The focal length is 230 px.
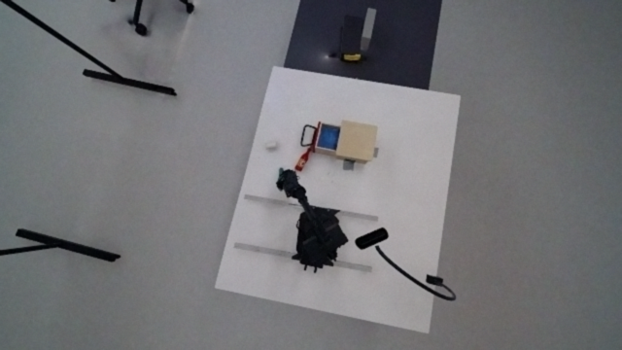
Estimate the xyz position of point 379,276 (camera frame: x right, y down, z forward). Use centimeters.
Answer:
(28.3, 42.0, 95.1)

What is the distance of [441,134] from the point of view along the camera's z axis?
103.5 cm

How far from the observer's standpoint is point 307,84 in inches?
42.88

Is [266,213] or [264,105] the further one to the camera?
[264,105]

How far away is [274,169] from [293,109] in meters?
0.297

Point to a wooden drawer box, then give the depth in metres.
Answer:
(357, 139), 0.934 metres

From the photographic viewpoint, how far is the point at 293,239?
983 mm

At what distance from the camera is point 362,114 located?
3.476ft

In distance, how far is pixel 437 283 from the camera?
894 mm

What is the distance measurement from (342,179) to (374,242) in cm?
42.5

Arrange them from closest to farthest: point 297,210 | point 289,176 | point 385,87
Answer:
point 289,176 → point 297,210 → point 385,87

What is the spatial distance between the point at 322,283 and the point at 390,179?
52.8 centimetres

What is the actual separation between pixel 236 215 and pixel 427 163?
86.8cm

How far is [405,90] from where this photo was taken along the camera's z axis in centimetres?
107.1

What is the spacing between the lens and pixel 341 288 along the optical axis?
949 mm

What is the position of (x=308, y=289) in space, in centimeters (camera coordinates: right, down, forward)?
(-1.0, 47.2, 95.1)

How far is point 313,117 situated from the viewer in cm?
106.4

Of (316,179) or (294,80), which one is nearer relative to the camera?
(316,179)
